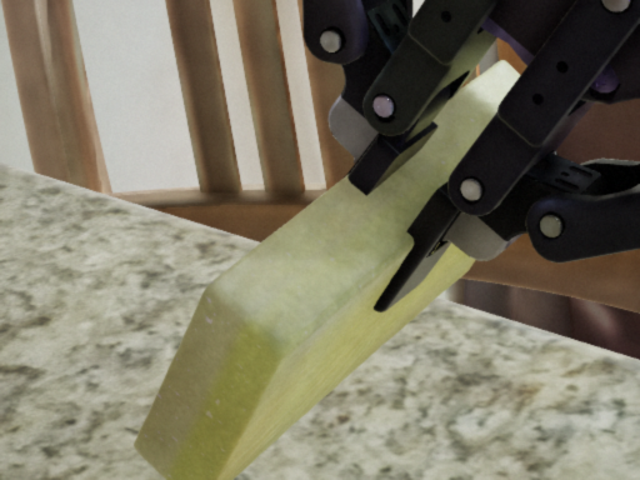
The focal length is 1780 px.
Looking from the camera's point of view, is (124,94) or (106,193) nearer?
(106,193)

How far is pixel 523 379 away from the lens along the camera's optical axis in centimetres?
53.4

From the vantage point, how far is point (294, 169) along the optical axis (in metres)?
1.18

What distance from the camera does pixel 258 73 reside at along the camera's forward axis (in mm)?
1159

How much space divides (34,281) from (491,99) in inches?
10.42

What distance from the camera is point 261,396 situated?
37.5cm

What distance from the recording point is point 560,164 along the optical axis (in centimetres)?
38.4

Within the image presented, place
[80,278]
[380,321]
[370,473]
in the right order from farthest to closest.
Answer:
[80,278] > [370,473] > [380,321]

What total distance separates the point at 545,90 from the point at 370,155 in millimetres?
51

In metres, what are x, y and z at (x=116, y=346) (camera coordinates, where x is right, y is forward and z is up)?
(-0.068, 0.594, -0.036)

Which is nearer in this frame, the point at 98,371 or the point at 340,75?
the point at 98,371

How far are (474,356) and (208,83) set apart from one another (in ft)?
2.14

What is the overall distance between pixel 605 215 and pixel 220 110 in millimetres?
829

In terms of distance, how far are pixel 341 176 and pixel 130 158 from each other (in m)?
0.29

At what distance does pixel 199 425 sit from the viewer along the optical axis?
0.39m

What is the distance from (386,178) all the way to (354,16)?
0.04 meters

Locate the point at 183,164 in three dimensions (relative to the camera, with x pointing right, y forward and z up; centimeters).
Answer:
(-11.1, 144.7, 6.1)

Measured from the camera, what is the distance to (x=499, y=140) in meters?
0.37

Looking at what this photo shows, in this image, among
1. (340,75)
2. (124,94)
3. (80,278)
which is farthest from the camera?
(124,94)

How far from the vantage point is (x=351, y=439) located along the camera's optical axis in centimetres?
52.4

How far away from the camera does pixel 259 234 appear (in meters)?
1.20

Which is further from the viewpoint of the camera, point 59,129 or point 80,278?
point 59,129

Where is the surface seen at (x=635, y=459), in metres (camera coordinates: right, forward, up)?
(0.087, 0.491, -0.060)
